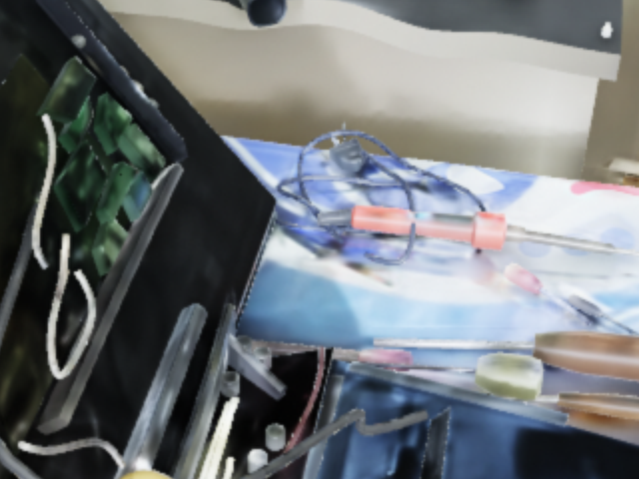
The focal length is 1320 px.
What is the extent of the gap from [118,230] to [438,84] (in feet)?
1.958

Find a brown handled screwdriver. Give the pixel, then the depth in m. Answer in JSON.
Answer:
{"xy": [632, 352], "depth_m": 0.902}

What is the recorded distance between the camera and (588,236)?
1.042 metres

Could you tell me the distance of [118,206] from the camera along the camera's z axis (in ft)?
2.656

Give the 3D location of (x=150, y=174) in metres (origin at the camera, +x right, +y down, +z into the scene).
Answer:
(-0.108, -0.042, 0.847)

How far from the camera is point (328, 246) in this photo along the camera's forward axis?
1029 millimetres

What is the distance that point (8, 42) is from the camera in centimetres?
81.1

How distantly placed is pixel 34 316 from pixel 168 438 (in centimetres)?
11.3

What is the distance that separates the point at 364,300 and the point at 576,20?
42.3 cm

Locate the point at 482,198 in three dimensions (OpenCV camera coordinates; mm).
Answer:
(133, -34, 1075)

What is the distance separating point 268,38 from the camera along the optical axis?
4.368 feet

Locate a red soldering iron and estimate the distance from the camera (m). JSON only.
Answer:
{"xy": [482, 236], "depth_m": 1.004}

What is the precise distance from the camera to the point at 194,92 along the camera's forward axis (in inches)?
54.76

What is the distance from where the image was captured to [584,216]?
105.9cm

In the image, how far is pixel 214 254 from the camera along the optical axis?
2.930 ft
